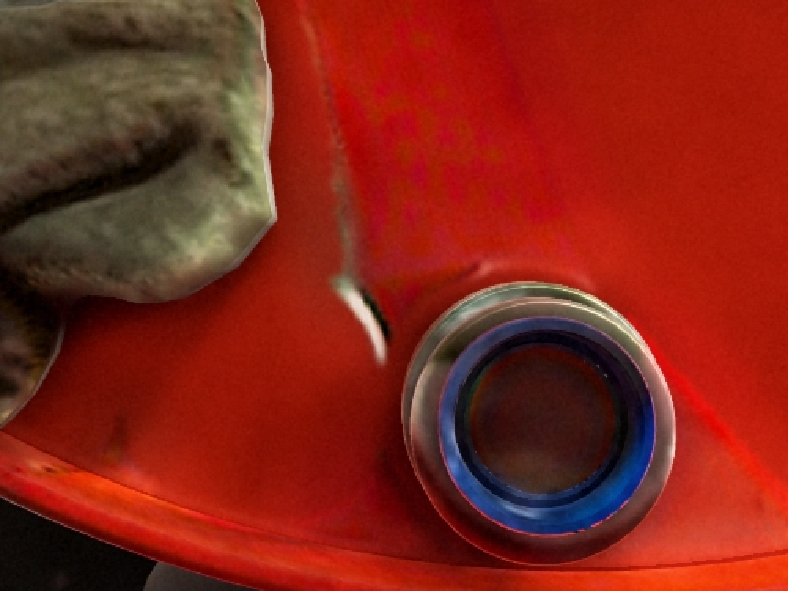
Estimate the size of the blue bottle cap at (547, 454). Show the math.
True size ≈ 4.1 cm
Endpoints: (547, 315), (547, 535)
Size in pixels = 535 − 315 = 220 px
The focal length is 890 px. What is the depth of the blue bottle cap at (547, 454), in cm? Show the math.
Depth = focal length × true size / size in pixels = 890 × 4.1 / 220 = 16.6 cm
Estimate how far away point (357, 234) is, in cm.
20.4
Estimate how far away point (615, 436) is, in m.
0.173
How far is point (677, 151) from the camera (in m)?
0.205
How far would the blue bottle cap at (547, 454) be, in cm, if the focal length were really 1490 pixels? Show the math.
Depth = focal length × true size / size in pixels = 1490 × 4.1 / 220 = 27.8 cm
